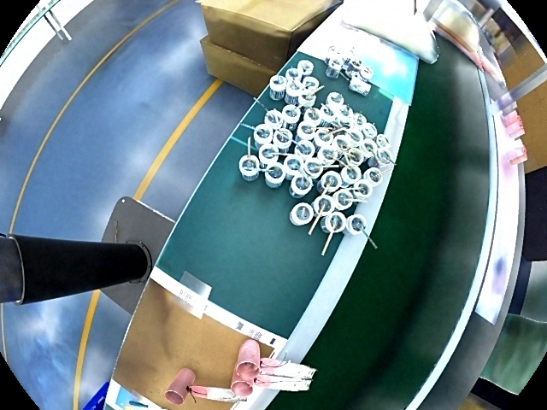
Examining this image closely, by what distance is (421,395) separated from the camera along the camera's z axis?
0.342m

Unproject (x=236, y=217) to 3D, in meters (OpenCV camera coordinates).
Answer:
(-0.072, 0.024, 0.409)

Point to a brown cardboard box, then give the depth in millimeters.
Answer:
[225,59], 1137 millimeters

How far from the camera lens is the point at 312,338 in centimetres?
37.3

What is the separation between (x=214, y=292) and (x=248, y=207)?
17.9 centimetres

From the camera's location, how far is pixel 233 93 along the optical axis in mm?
1358

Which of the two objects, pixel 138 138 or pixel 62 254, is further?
pixel 138 138

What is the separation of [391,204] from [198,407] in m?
0.664

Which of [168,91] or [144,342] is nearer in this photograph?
[144,342]

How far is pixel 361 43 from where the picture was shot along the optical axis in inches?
20.93

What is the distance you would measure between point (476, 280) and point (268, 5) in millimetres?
1444

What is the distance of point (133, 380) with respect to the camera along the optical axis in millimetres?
316

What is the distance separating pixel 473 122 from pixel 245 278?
966 mm

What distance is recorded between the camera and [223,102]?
4.397 ft

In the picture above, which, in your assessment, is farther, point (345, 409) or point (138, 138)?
point (138, 138)

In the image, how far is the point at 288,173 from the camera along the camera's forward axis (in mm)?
390

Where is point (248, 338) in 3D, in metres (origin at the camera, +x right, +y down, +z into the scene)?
(-0.050, 0.265, 0.365)

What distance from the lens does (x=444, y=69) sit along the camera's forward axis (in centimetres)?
57.6
